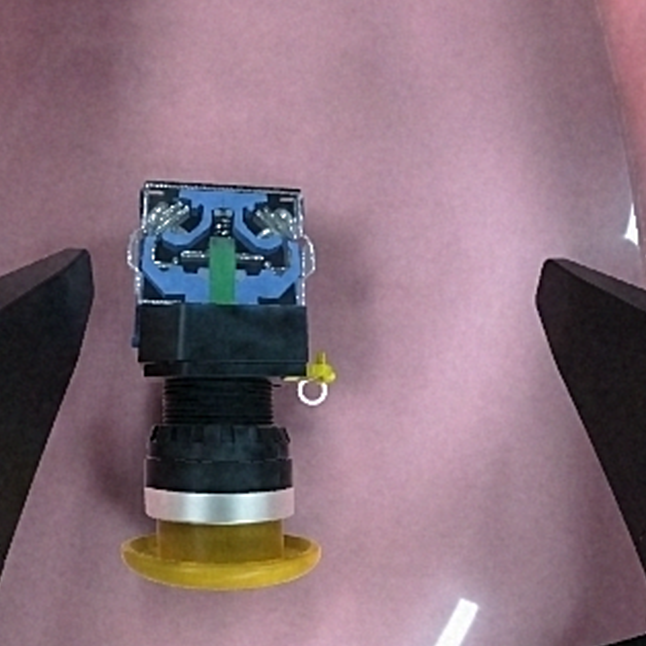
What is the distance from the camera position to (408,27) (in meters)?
0.16

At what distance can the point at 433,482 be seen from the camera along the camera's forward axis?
5.83 inches

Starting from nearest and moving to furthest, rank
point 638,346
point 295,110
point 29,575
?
1. point 638,346
2. point 29,575
3. point 295,110

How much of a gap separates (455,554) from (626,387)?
7.7 cm

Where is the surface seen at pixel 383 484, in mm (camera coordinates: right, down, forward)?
(14, 39, 145)

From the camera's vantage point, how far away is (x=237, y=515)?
105mm

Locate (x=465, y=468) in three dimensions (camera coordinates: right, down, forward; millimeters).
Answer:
(36, 38, 151)

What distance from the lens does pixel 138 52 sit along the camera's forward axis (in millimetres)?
140

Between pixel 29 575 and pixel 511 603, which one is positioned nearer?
pixel 29 575

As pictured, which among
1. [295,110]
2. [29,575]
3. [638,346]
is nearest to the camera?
[638,346]

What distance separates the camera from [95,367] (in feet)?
0.43

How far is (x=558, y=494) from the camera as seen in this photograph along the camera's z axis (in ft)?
0.52

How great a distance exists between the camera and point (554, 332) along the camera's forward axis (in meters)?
0.11

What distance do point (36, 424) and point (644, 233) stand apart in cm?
17.5

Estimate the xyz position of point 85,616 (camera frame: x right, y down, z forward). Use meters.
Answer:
(-0.053, 0.071, 0.125)

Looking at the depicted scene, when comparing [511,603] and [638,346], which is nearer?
[638,346]

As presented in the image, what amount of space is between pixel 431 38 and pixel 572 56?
5.5 cm

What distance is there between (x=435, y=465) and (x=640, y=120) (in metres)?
0.13

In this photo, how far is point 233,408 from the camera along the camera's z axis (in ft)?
0.37

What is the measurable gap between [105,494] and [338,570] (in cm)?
5.6

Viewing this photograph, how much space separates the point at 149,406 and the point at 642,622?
0.16 m

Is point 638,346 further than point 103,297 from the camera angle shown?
No

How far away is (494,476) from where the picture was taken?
0.15m
